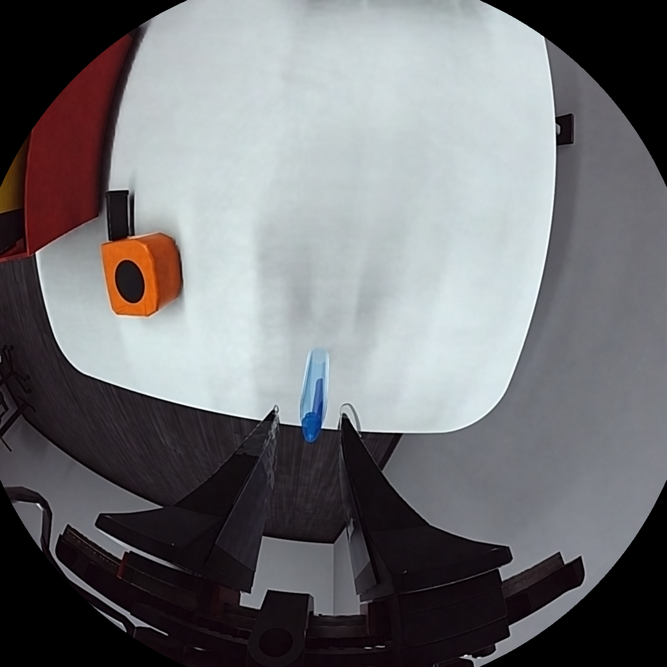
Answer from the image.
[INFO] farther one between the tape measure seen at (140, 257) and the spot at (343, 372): spot at (343, 372)
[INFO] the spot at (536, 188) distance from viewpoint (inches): 4.0
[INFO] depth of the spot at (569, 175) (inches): 11.1
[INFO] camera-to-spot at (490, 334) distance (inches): 5.9
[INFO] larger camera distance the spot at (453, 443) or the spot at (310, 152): spot at (453, 443)
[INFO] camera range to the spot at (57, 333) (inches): 6.0
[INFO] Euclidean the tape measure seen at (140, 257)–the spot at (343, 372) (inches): 5.6
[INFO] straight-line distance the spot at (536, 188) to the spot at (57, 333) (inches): 17.4
